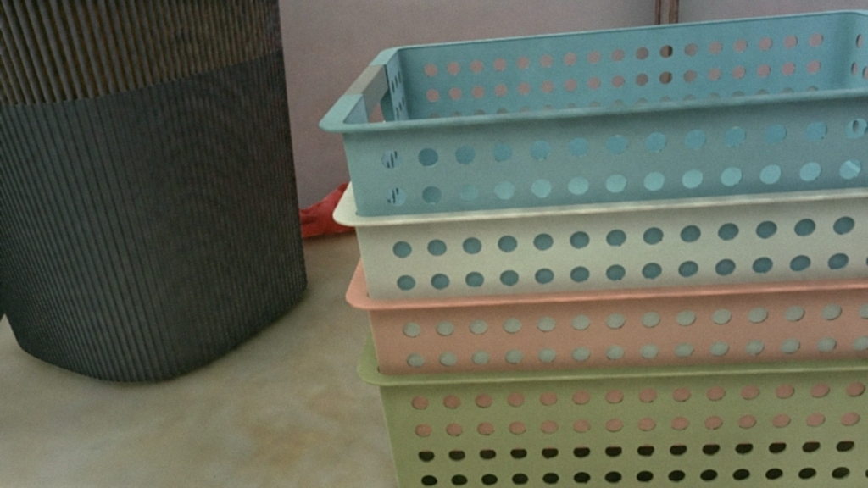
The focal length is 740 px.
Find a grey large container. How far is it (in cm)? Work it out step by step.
Location: (205, 170)
Endpoints: (153, 12), (153, 380)
Span in pixels = 380 − 12 = 368 px
Actual span ≈ 24.1 cm
Depth = focal length × actual span / span in pixels = 740 × 24.1 / 368 = 48.5 cm
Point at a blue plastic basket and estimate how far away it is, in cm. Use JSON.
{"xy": [798, 158], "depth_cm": 28.2}
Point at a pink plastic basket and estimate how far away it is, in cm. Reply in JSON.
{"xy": [395, 344], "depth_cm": 32.8}
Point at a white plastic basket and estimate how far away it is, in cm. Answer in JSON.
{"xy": [739, 207], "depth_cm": 29.0}
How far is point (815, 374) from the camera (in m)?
0.318
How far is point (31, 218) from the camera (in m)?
0.462
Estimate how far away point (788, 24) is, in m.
0.444
